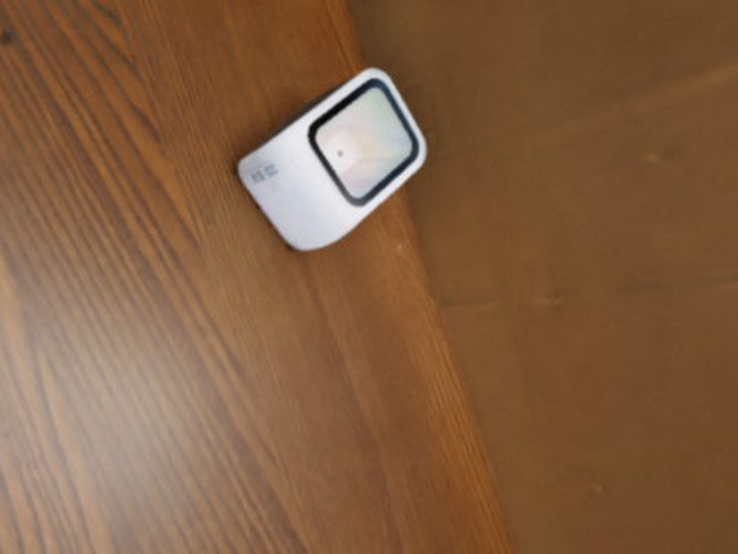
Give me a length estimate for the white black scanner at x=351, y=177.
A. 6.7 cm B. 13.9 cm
B. 13.9 cm
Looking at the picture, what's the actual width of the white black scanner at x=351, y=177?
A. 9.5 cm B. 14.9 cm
A. 9.5 cm
